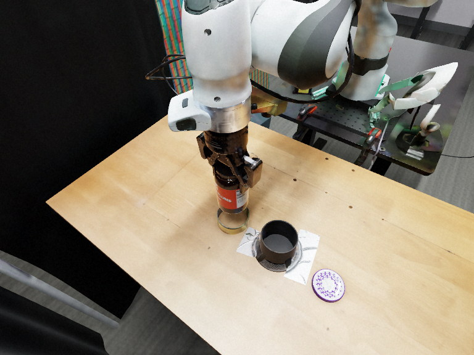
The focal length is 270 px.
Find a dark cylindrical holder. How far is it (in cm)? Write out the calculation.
Position in the image: (276, 247)
Edges: (272, 271), (283, 220)
Apparent size = sqrt((283 - 272)**2 + (271 - 220)**2) = 52 px
Physical size ~ 11.2 cm
Distance = focal length * physical size / apparent size = 270 * 11.2 / 52 = 58.2 cm
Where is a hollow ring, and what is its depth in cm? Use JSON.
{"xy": [223, 227], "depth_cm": 63.5}
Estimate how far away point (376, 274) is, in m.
0.574
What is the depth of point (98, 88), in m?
0.815
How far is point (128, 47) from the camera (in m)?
0.885
